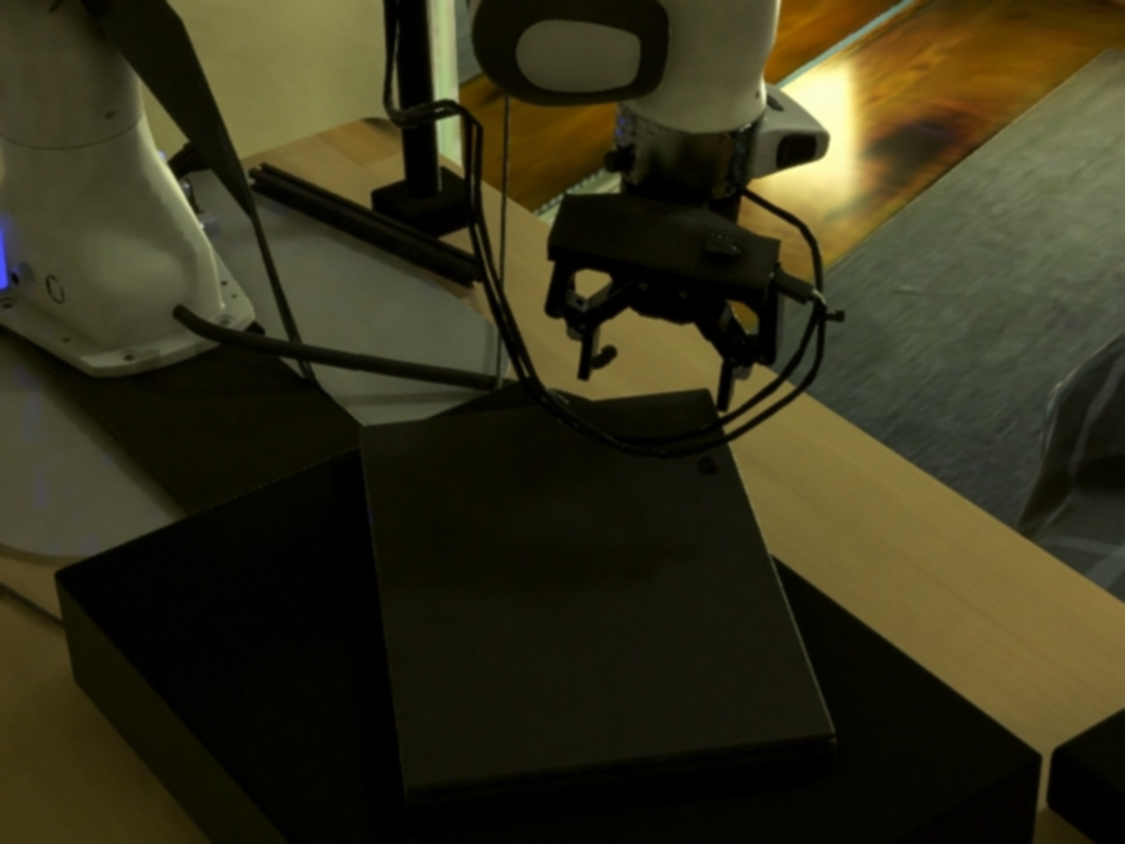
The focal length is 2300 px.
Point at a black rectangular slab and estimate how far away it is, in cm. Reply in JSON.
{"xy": [529, 553], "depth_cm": 135.0}
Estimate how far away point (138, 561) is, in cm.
139.3
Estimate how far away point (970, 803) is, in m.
1.203
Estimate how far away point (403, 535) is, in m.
1.369
